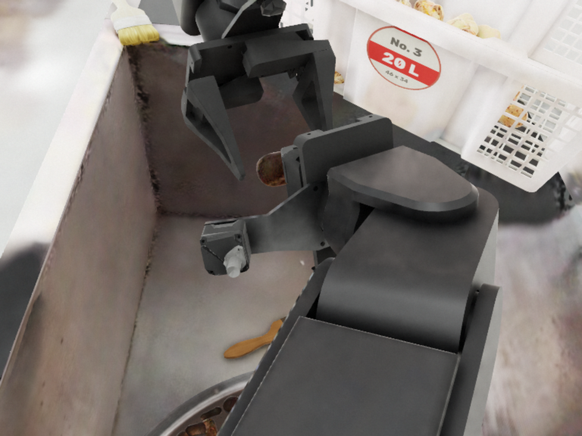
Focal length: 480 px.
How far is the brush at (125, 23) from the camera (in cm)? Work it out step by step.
True size ≈ 5.2 cm
Edge pixels: (114, 28), (146, 15)
Size in pixels = √((146 - 114)² + (28 - 15)²) = 35 px
Distance from the camera = focal length × true size / size in pixels = 480 × 5.2 / 35 = 71.3 cm
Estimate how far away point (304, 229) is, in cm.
30.8
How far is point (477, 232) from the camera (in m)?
0.21
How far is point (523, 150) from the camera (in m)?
0.56
